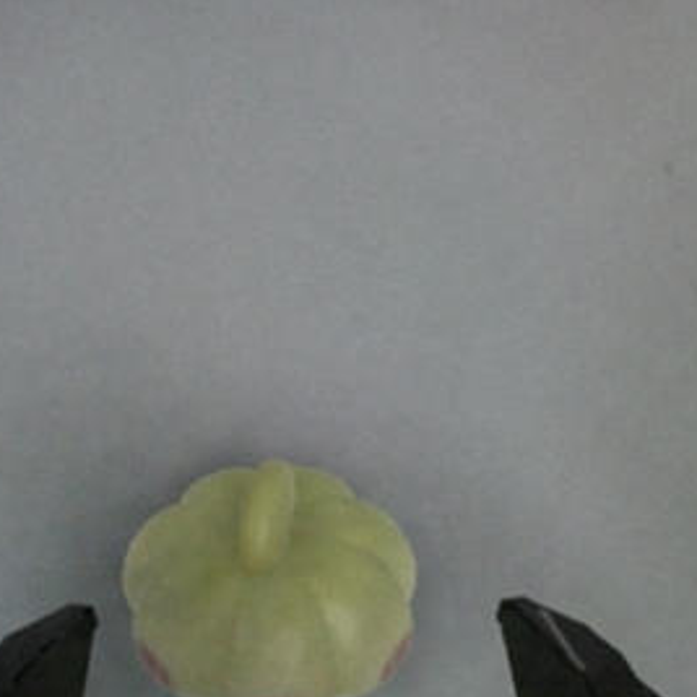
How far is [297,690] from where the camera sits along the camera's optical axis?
73 mm

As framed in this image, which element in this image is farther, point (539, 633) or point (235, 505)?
point (235, 505)

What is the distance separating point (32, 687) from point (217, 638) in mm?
31

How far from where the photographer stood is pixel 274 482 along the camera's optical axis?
87 millimetres

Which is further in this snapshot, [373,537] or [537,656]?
[373,537]

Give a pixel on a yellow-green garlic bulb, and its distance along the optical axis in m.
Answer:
(266, 615), 0.076 m

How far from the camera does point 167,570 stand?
0.272ft

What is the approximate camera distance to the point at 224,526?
9.1 centimetres

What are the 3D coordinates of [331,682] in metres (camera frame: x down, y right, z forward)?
(0.057, -0.001, 0.077)

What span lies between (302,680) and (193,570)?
26 millimetres

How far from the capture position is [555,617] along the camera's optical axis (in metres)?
0.079

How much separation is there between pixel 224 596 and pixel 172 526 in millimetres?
19

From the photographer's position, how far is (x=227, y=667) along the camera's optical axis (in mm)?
73

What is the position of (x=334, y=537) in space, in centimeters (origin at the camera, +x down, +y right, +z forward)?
(3.5, -0.2, 9.2)

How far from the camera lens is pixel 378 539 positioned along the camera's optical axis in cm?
9.5

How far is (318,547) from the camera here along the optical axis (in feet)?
0.292
